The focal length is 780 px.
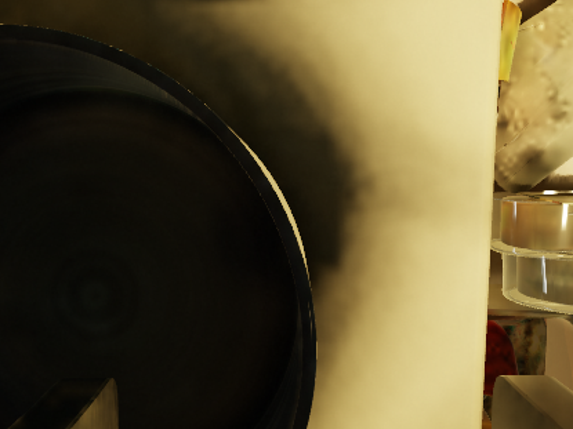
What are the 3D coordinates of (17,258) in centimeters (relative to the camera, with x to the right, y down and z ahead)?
(-6.2, 1.0, 18.0)

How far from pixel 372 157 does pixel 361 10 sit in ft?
0.107

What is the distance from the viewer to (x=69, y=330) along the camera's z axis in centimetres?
18.0

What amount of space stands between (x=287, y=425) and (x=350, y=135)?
68mm

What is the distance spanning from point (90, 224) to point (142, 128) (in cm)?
2.5

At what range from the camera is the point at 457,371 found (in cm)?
17.7

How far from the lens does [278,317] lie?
6.90 inches

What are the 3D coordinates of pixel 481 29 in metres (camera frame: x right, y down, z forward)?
(0.042, -0.040, 0.170)

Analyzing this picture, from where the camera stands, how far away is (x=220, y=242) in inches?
6.90

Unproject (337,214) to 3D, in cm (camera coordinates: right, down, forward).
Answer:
(1.2, 0.0, 17.7)

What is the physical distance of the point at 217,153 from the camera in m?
0.174

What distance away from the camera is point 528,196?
13.38 inches

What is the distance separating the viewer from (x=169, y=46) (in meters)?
0.178

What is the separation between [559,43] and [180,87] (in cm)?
24.6

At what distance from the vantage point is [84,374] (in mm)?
181

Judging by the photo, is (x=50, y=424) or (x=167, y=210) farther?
(x=167, y=210)

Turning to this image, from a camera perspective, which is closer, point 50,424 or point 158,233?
point 50,424

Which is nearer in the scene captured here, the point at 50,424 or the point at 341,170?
the point at 50,424

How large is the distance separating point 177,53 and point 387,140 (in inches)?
2.03

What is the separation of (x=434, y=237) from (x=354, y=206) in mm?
19

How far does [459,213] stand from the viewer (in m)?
0.174
